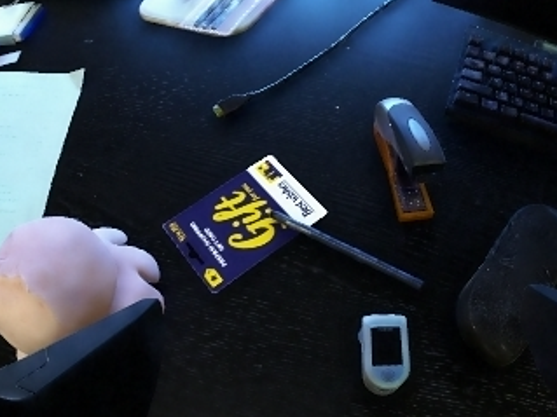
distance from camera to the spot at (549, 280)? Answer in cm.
From where the picture was taken, the spot at (549, 280) is about 36.8 centimeters away.

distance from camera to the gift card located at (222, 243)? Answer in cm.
From where the picture was taken, the gift card located at (222, 243) is about 45.3 centimeters away.

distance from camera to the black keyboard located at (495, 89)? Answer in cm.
From where the picture was taken, the black keyboard located at (495, 89) is about 50.9 centimeters away.

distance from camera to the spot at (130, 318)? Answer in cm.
From where the picture was taken, the spot at (130, 318) is about 9.4 centimeters away.

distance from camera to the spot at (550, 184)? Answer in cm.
From where the picture was taken, the spot at (550, 184) is about 47.3 centimeters away.

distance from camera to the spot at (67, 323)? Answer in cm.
From where the picture was taken, the spot at (67, 323) is about 31.7 centimeters away.

